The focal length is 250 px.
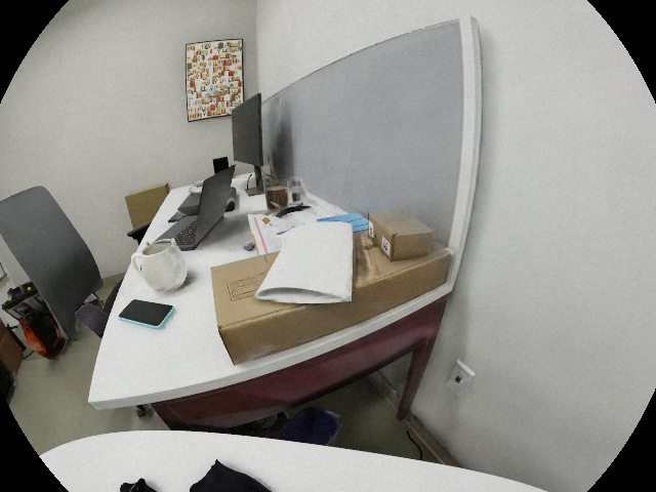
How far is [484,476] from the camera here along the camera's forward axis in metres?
0.147

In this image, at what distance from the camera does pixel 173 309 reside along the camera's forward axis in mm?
426

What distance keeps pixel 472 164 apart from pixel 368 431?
1006 mm

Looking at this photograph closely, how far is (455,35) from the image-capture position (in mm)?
292

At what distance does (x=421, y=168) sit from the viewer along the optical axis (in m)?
0.491

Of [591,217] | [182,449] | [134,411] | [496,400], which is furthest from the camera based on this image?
[134,411]

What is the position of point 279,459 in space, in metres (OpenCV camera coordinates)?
(-0.055, 0.240, 0.200)

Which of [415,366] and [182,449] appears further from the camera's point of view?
[415,366]

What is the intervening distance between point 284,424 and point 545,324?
66.4 centimetres

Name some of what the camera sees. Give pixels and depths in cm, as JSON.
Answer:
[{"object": "small brown cardboard box", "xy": [407, 235], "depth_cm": 41.3}, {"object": "desk chair", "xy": [71, 282], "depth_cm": 62.8}, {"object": "laptop", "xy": [217, 197], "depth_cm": 76.4}, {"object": "white envelope", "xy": [309, 277], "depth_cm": 35.8}, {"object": "large brown cardboard box", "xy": [239, 282], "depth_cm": 38.9}, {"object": "white mug", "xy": [163, 260], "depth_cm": 45.3}]

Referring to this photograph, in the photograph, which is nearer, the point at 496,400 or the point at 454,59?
the point at 454,59

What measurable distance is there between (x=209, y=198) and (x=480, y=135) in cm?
71.5

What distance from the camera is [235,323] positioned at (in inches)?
11.92

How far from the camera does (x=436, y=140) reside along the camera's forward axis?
433mm

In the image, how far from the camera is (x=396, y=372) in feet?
2.793

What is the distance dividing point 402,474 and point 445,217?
45.2cm

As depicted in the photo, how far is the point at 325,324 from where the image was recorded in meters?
0.370

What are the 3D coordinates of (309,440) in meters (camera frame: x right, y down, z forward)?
(-0.068, 0.700, 0.694)
